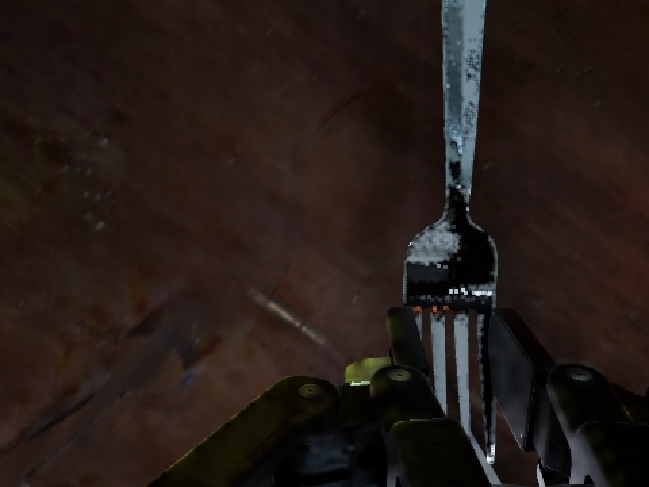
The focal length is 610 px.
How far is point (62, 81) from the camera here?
0.769 ft

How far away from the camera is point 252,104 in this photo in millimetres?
228

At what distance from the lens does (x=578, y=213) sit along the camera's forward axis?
22.3 centimetres

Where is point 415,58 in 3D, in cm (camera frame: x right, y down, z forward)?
(3.3, -6.7, 21.7)

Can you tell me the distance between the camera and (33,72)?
23.5 centimetres

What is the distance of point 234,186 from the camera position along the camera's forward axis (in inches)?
9.29

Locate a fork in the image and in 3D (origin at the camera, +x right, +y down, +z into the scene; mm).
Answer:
(461, 252), at (38, 2, 167)

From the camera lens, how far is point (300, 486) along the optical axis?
0.117m

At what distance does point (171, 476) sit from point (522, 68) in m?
0.181

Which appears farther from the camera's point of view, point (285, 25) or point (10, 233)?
point (10, 233)

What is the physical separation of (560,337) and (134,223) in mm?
174

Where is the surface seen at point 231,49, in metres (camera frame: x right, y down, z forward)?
(-0.034, -0.071, 0.224)

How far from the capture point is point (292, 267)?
9.49 inches

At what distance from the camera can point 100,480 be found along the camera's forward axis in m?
0.275

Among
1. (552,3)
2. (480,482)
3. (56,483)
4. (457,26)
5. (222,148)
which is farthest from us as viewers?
(56,483)

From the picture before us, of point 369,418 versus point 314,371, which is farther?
point 314,371

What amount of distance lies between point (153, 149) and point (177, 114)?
1.7cm
